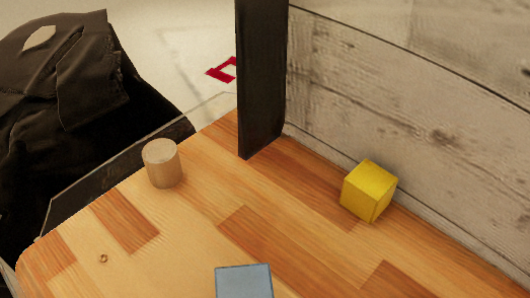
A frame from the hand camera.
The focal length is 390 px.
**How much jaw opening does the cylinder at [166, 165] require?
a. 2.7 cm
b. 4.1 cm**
a

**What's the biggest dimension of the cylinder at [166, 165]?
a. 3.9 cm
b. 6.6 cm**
a

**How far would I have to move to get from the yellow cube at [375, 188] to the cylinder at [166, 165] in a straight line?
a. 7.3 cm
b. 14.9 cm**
b

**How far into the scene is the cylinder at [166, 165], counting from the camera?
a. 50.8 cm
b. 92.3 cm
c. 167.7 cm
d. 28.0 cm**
d

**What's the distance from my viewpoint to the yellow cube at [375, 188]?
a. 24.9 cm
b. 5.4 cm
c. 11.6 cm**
a

